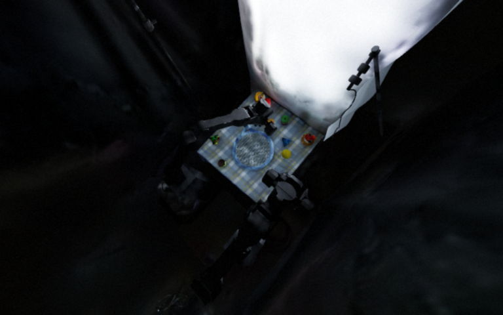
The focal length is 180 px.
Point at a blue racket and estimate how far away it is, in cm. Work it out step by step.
Location: (247, 167)
Endpoints: (244, 168), (262, 131)
Size in pixels = sqrt((262 - 244)^2 + (168 - 131)^2) = 41 px
True size ≈ 23.0 cm
Depth = focal length * true size / size in pixels = 180 * 23.0 / 41 = 101.0 cm
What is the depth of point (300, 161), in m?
0.943
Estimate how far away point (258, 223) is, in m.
0.455
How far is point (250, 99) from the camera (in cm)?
109.2
